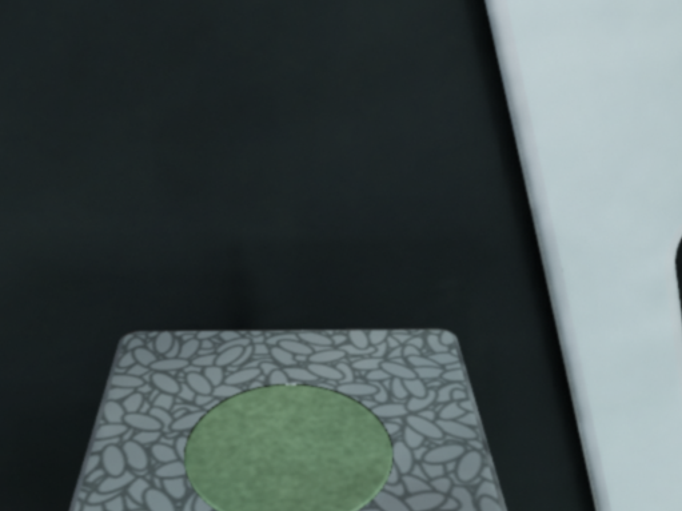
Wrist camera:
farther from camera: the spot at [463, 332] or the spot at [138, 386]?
the spot at [463, 332]
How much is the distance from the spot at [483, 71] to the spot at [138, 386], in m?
0.074 m
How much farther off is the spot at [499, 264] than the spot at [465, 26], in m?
0.022 m
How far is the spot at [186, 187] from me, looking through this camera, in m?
0.138 m
